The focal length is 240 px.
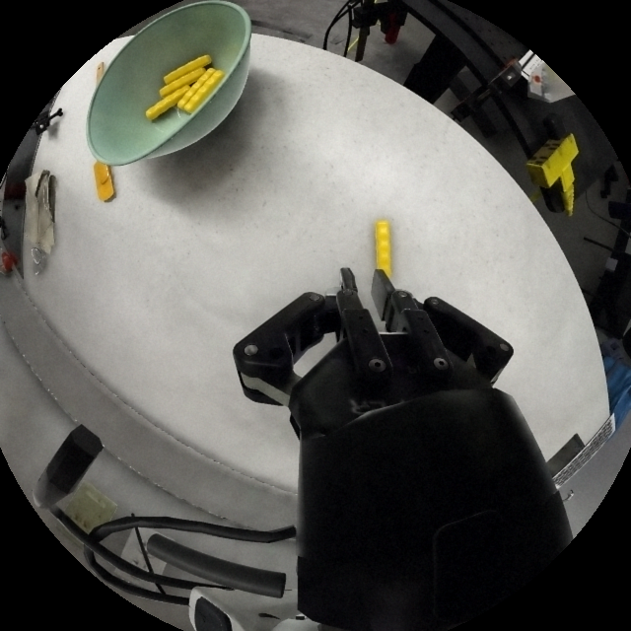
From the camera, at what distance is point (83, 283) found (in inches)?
9.45

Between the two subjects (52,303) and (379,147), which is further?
(52,303)

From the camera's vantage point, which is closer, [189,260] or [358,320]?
[358,320]

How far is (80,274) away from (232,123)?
1.058 feet

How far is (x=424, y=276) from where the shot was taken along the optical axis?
0.685 feet

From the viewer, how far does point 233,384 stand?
0.902 feet

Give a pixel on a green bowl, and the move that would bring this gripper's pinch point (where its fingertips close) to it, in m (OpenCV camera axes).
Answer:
(137, 136), offset (-0.209, -0.150, -0.033)

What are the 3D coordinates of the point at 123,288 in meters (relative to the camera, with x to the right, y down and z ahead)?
(-0.253, -0.036, 0.237)

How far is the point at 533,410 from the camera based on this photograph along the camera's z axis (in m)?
0.27

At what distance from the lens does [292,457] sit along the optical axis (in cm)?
32.7

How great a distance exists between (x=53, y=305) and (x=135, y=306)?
302 mm

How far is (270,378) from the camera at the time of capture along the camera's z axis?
0.09 metres

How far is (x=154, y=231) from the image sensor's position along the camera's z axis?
208 mm

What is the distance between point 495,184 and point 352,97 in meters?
0.17

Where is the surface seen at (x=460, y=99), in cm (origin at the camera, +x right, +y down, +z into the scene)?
(73.7, -109.6, 66.1)

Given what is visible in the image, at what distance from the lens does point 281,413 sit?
0.29m

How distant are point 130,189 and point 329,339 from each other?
0.967 feet

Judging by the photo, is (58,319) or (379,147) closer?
(379,147)
